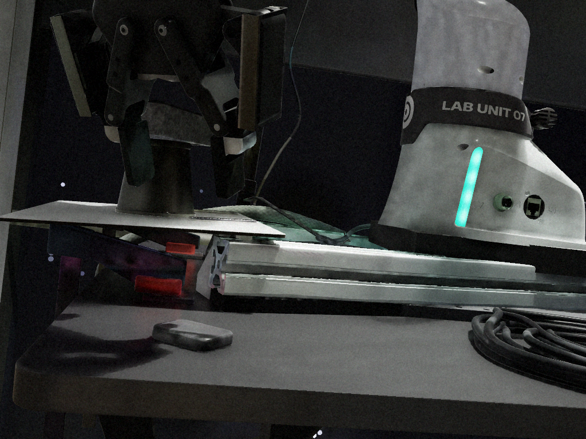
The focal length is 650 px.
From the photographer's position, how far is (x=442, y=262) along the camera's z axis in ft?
1.801

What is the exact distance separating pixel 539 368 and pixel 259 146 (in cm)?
62.1

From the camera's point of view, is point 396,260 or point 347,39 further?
point 347,39

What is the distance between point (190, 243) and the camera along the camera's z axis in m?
0.755

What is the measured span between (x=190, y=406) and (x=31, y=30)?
4.333ft

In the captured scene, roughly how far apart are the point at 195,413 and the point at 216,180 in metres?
0.131

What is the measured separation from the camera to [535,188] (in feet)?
2.025

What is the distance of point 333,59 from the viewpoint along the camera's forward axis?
1.536 m

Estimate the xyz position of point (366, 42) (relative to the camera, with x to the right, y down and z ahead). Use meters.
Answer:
(0.175, -0.422, 1.544)

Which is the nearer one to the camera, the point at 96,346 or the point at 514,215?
the point at 96,346

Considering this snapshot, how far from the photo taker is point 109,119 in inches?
15.21

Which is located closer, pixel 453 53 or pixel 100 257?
pixel 100 257

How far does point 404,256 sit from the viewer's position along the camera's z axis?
534 millimetres

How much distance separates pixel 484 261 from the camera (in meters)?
0.572

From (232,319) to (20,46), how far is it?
3.710 ft

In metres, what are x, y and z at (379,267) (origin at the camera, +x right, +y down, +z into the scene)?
(0.070, 0.039, 0.524)

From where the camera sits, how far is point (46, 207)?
576 millimetres
